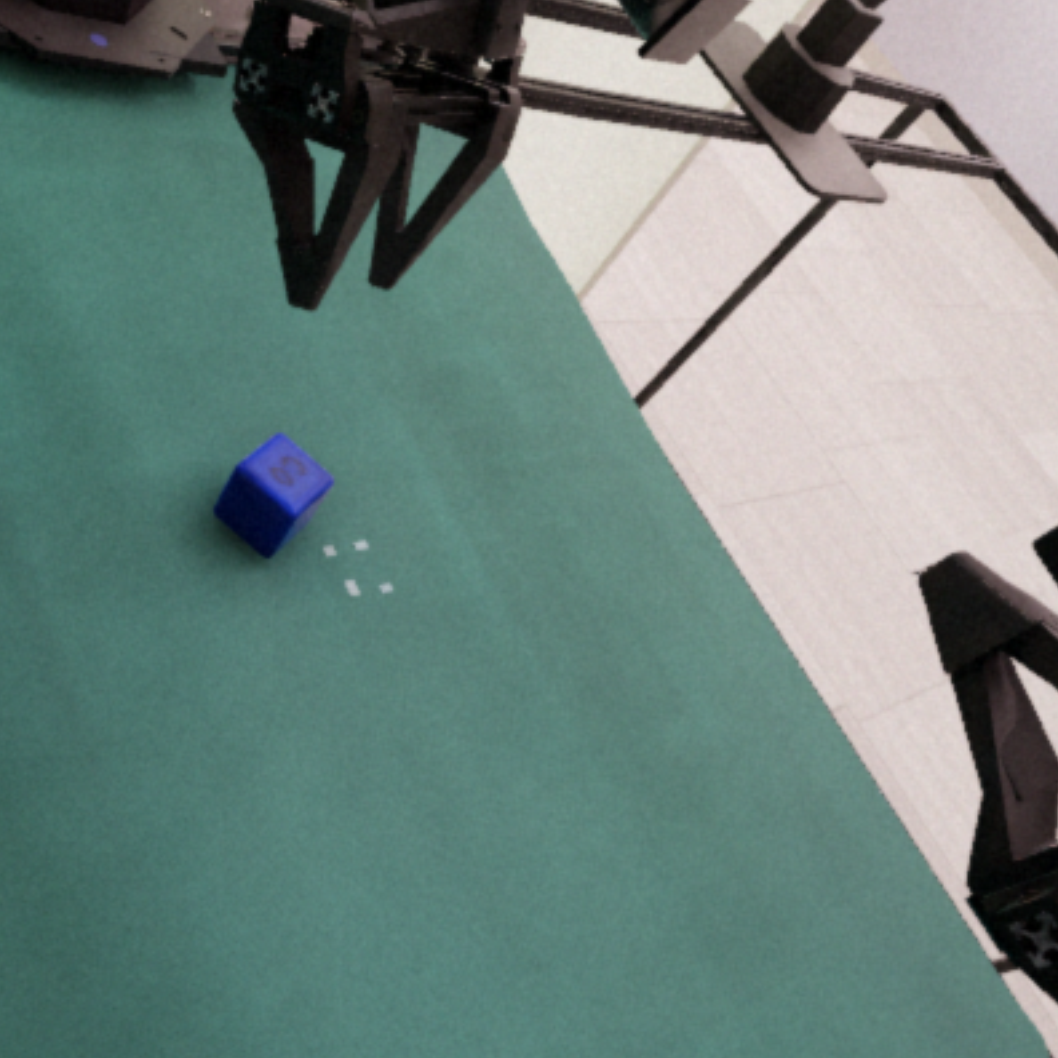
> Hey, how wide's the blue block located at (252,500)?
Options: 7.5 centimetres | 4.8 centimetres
4.8 centimetres
